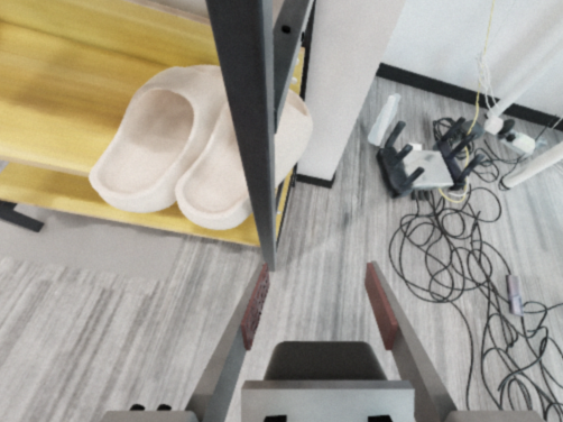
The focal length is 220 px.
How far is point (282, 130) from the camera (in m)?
0.29
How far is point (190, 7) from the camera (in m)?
0.34
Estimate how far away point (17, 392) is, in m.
0.42
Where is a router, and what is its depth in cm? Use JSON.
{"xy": [436, 167], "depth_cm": 78.8}
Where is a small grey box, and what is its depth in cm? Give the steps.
Pixel: (517, 301)
Edge pixels: (511, 275), (517, 316)
Span in pixels = sqrt((517 - 511)**2 + (316 - 275)**2) = 41 px
Actual span ~ 13.0 cm
Distance from the camera = focal length * actual span / span in pixels = 220 * 13.0 / 41 = 69.8 cm
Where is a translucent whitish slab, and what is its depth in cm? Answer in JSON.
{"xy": [386, 118], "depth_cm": 72.7}
